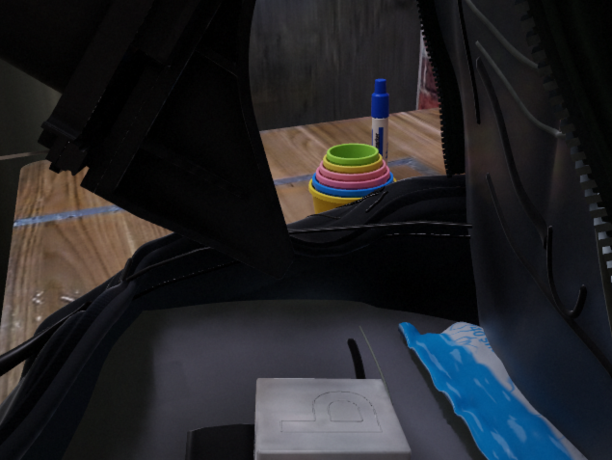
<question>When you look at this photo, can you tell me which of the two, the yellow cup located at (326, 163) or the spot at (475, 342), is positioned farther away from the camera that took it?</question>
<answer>The yellow cup located at (326, 163).</answer>
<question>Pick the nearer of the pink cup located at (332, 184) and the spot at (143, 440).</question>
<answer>I'd say the spot at (143, 440).</answer>
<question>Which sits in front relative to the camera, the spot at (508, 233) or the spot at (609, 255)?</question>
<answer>The spot at (609, 255) is in front.</answer>
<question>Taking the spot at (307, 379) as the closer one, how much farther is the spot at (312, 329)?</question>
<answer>The gap is 11.9cm.</answer>
